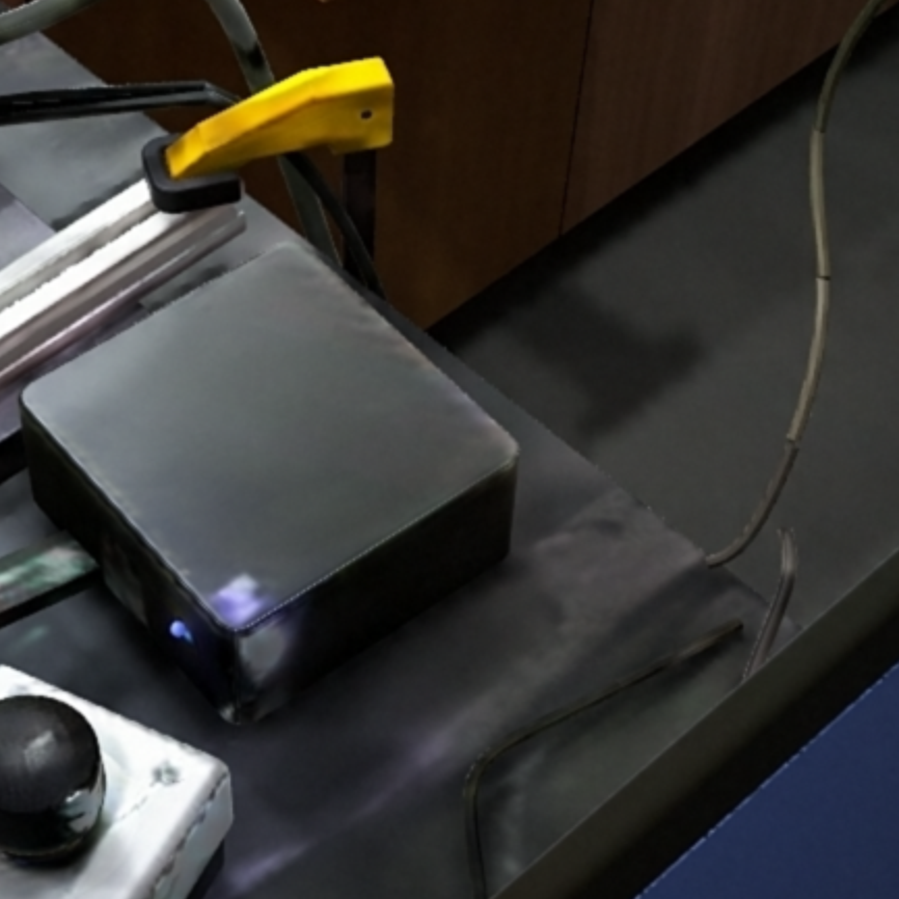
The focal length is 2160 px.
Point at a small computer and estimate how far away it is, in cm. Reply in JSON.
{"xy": [258, 493], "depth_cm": 65.0}
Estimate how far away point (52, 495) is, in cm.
69.1
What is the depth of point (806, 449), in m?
1.789
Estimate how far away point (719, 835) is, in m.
0.254
